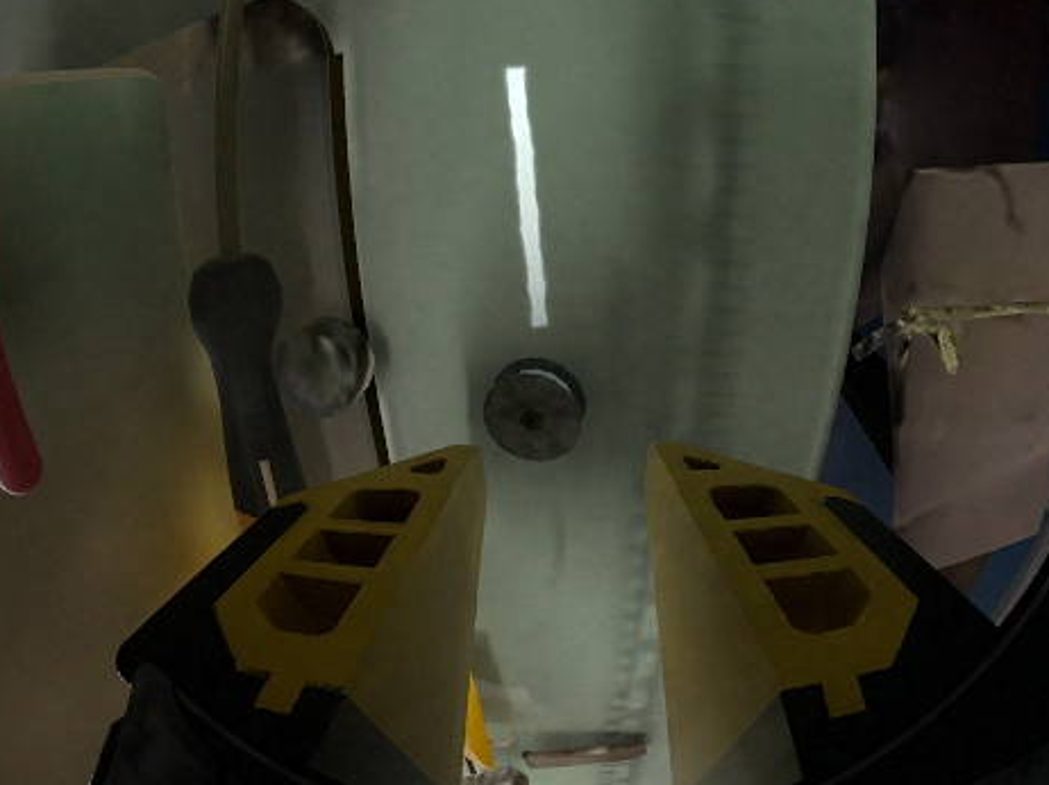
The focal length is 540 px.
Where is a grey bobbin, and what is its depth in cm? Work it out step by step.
Location: (521, 384)
Opposite edges: (513, 455), (558, 365)
Size in the image = sqrt((558 - 513)^2 + (455 - 365)^2) = 101 px
Physical size: about 2.3 cm
Distance = focal length * physical size / size in the image = 540 * 2.3 / 101 = 12.3 cm
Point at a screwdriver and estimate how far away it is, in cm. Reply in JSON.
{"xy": [253, 309], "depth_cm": 10.2}
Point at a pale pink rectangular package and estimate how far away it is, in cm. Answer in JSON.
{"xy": [982, 316], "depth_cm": 32.3}
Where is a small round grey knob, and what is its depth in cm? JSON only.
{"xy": [343, 361], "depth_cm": 11.1}
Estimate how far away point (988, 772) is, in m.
0.011
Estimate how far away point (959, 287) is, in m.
0.326
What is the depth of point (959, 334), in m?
0.340
